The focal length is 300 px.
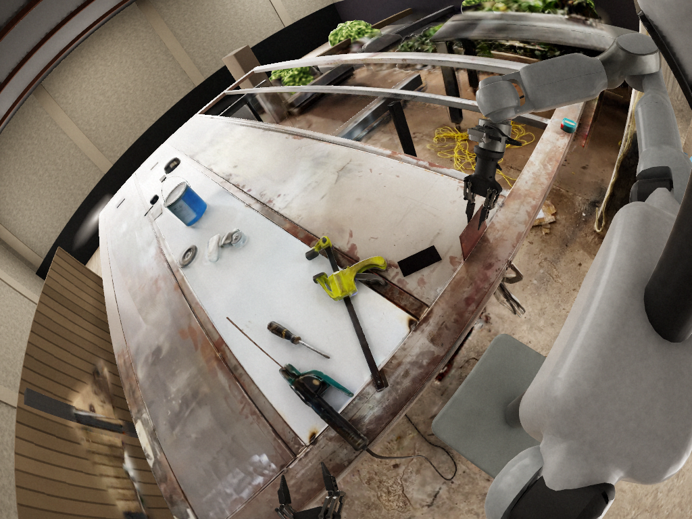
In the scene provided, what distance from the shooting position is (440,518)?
40.86 inches

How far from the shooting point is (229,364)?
821 millimetres

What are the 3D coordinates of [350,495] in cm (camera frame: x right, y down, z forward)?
(2.3, 126.2, 126.0)

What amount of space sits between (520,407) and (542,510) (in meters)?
0.190

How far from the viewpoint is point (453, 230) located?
2.583ft

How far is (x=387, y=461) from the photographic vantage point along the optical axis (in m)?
1.314

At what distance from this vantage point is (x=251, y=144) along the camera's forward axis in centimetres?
164.2

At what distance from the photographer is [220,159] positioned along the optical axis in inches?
67.38

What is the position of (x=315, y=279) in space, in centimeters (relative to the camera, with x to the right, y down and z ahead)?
(-8.5, 5.5, 83.1)

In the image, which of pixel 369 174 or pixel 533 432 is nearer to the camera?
pixel 533 432

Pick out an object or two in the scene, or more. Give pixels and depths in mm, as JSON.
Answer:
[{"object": "blue paint can", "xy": [192, 205], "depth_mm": 1307}, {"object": "electrode holder", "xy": [303, 386], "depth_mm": 662}, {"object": "yellow green bar clamp", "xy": [342, 278], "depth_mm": 804}, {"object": "rusty steel frame bar", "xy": [467, 285], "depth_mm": 689}]

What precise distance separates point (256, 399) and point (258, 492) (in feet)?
0.850

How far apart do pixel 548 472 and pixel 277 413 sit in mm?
648

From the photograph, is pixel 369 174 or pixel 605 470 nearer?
pixel 605 470

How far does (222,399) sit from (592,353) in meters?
0.870

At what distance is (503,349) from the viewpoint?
46.84 inches

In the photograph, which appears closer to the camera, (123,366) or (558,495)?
(558,495)

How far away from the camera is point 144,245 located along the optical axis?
1.526m
